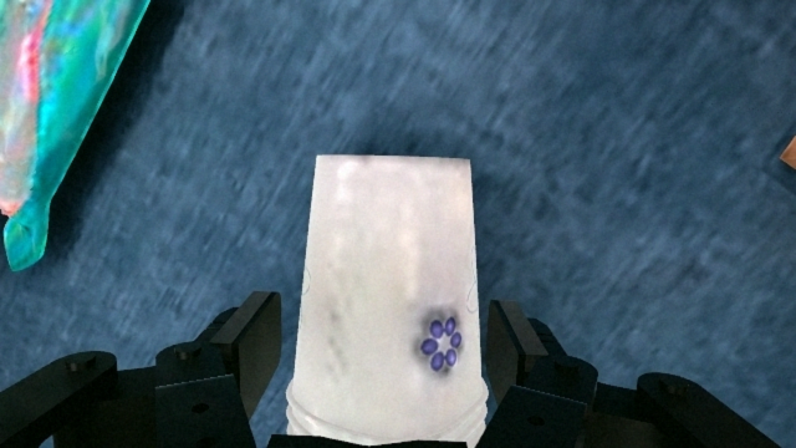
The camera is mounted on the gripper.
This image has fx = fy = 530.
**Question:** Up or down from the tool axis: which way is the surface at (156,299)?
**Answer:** Go down.

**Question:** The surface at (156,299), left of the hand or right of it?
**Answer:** Left.

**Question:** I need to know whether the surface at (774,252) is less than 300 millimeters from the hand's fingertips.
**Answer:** yep

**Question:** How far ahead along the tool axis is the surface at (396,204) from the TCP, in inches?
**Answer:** Approximately 0.4 inches.

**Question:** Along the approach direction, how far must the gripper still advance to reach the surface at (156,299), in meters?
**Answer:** The surface at (156,299): 0.065 meters.

